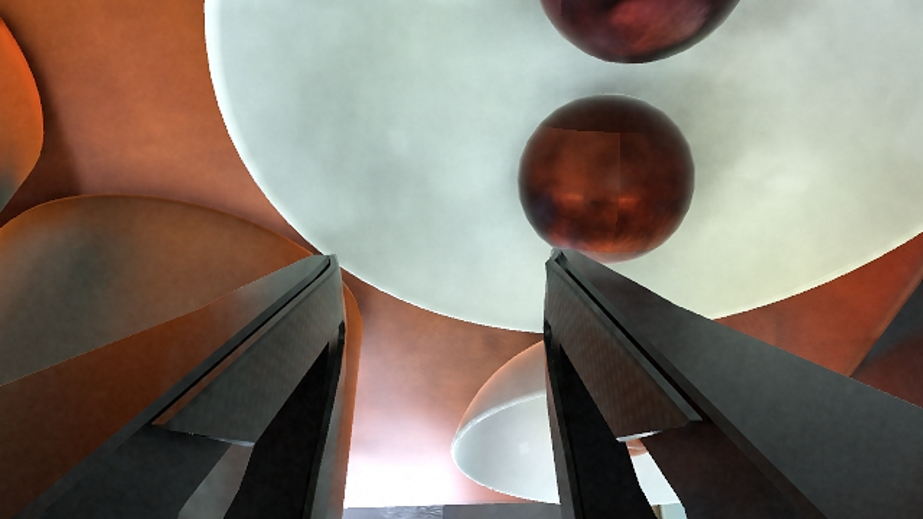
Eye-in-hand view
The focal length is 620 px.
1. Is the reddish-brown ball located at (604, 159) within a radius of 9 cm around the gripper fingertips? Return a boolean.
True
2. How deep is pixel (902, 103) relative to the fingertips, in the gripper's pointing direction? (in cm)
About 6.7 cm.
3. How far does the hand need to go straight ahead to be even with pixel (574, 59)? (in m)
About 0.095 m.
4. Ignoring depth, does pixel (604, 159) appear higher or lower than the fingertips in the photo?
Higher.
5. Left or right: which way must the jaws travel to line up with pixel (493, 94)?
Right.
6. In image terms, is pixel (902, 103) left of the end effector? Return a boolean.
False
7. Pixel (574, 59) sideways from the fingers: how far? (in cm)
Right by 3.4 cm.
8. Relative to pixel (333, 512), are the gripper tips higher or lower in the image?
Higher.
